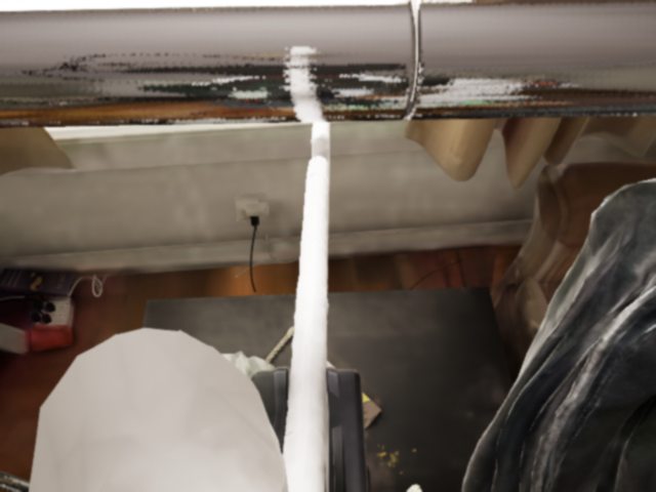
quick q: the surface at 323,261 under 0.3 ft from the cam?

Nope.

The surface at 363,317 is less than 3 ft from camera, true?

Nope.

How far apart are the surface at 142,248 and the surface at 333,238 in real space, point to point? (in feet)

2.1 ft

Based on this photo, what's the distance between the surface at 341,146 and the surface at 153,223? (in feet)

My estimate is 2.3 ft.

How far away from the viewer does the surface at 333,238 sit? (in feet)

6.1 ft, roughly.

How far into the scene is the surface at 141,204, counting from the camera? (in feet)

It's roughly 5.4 ft from the lens.

